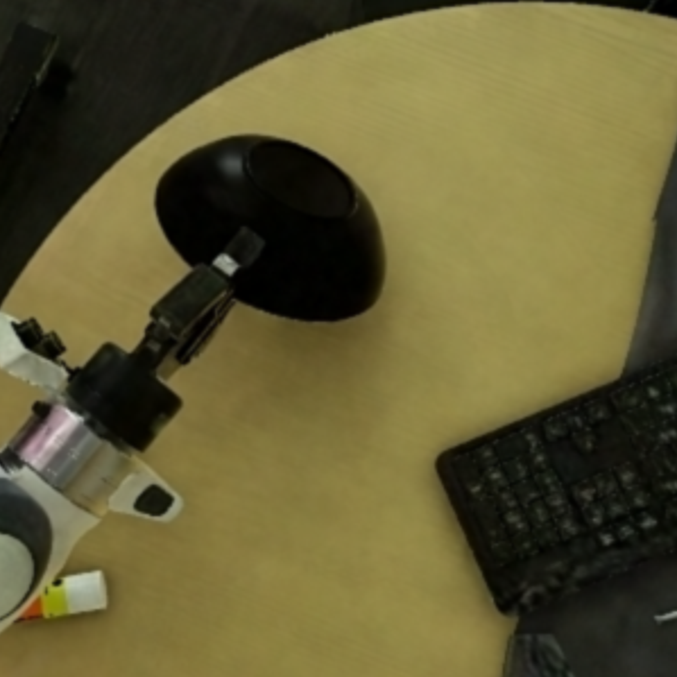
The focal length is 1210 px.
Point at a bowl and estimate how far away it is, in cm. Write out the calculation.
Location: (327, 227)
Edge pixels: (181, 157), (377, 298)
Size in the image = √((377 - 181)² + (298 - 157)²) = 241 px
Physical size ≈ 19.0 cm
Depth = focal length · physical size / size in the image = 1210 · 19.0 / 241 = 95.4 cm
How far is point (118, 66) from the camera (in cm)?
184.0
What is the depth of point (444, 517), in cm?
100.4
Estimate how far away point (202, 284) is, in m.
0.851
